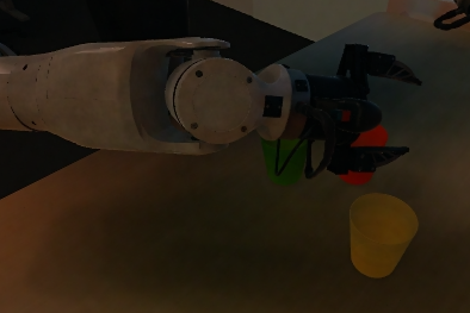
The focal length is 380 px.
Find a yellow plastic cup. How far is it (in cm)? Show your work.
Pixel: (389, 224)
Endpoints: (355, 266), (396, 197)
Apparent size = sqrt((396 - 355)^2 + (266 - 197)^2) = 80 px
Physical size: about 9.9 cm
Distance from the camera = focal length * physical size / apparent size = 380 * 9.9 / 80 = 47.0 cm
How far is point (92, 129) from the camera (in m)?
0.364
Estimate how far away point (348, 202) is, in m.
0.578
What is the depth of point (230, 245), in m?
0.517
